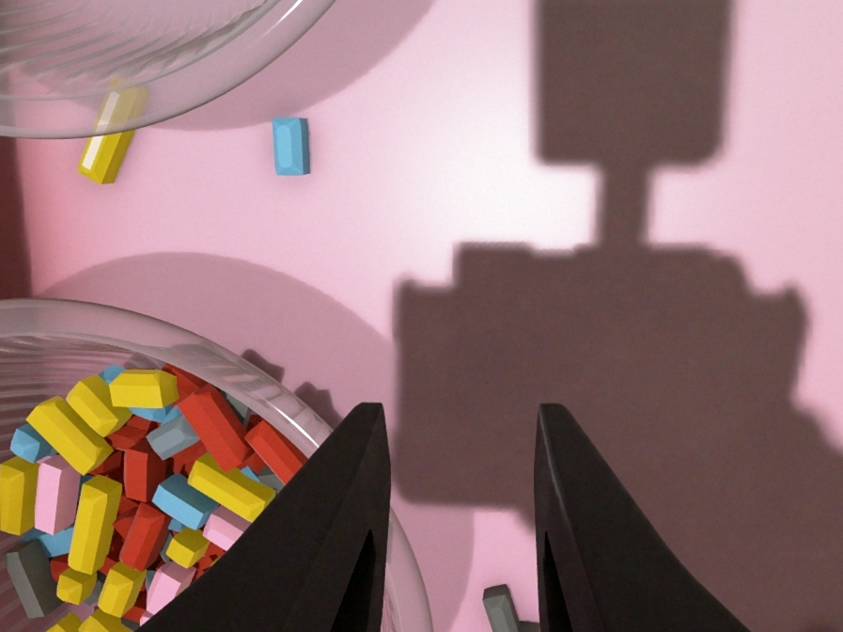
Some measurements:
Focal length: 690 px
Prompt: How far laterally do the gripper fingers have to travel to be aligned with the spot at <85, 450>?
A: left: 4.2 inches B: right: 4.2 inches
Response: A

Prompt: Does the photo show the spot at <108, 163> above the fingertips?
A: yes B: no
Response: A

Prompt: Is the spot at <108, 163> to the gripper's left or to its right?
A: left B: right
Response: A

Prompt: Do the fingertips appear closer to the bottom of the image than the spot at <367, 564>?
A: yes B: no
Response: B

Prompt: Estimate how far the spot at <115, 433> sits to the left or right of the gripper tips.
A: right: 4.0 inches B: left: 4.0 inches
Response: B

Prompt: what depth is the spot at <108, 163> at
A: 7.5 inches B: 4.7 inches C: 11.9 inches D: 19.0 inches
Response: A

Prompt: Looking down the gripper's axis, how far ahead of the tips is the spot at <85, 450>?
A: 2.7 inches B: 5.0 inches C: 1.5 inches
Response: A

